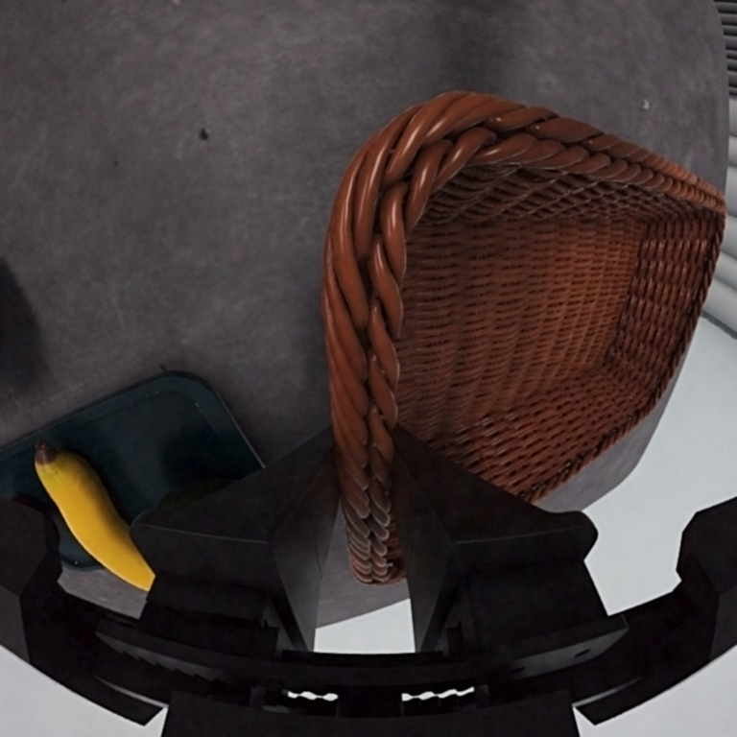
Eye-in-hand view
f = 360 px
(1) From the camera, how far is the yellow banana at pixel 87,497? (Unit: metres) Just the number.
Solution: 0.168
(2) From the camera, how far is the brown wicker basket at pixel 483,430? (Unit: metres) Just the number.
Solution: 0.212
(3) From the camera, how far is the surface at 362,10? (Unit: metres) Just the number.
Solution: 0.108
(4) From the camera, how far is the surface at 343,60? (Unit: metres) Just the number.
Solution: 0.123
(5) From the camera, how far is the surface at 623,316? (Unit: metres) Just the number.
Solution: 0.244
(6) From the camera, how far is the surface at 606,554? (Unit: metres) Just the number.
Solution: 0.492
